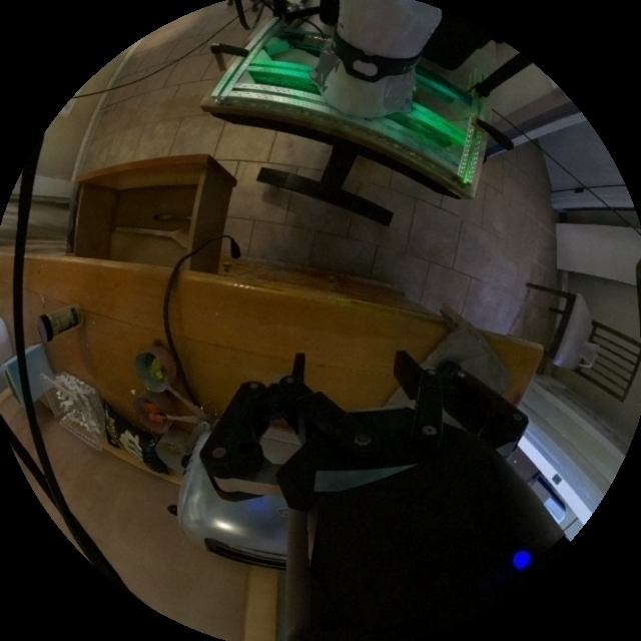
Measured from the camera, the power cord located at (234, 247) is 43.4 centimeters away.
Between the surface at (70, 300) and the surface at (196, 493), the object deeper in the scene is the surface at (70, 300).
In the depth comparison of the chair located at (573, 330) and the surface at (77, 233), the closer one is the surface at (77, 233).
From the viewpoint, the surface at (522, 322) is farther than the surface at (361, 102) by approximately 101.7 centimeters.
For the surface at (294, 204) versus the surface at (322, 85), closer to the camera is the surface at (322, 85).
